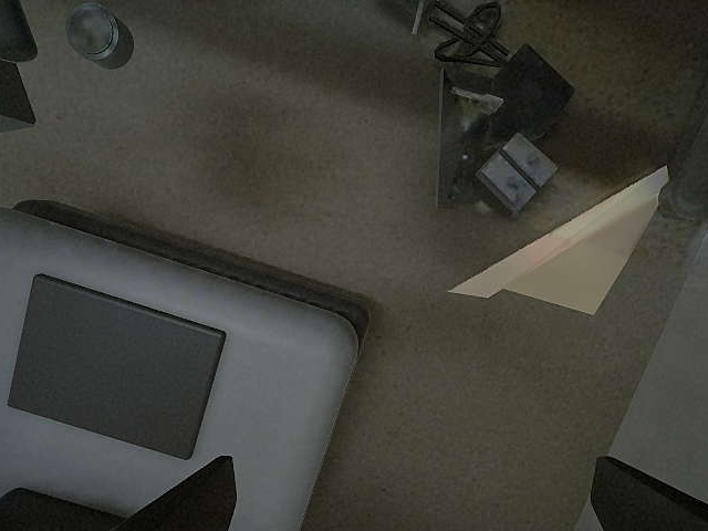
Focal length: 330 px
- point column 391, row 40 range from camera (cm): 49
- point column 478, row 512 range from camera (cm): 57
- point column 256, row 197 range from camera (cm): 53
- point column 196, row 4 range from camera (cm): 50
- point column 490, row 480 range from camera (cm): 56
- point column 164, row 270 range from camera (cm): 37
